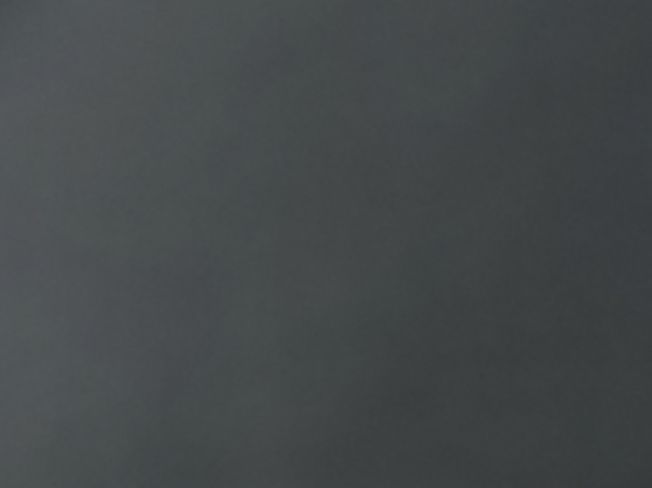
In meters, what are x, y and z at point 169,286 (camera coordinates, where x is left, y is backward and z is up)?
(0.012, -0.118, -0.003)

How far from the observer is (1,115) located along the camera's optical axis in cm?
12.0

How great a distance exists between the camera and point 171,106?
0.391 feet

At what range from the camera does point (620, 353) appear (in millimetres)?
116

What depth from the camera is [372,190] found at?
118mm

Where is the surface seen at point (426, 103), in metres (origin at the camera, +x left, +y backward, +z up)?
(-0.008, -0.118, 0.011)

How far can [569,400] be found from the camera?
0.116 meters

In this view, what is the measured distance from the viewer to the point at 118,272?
11.9 centimetres

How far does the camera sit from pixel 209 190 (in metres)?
0.119

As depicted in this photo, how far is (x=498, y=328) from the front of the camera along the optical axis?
0.117 m

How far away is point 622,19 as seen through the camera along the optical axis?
0.118m

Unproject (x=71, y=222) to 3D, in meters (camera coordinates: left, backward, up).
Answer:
(0.020, -0.119, 0.002)
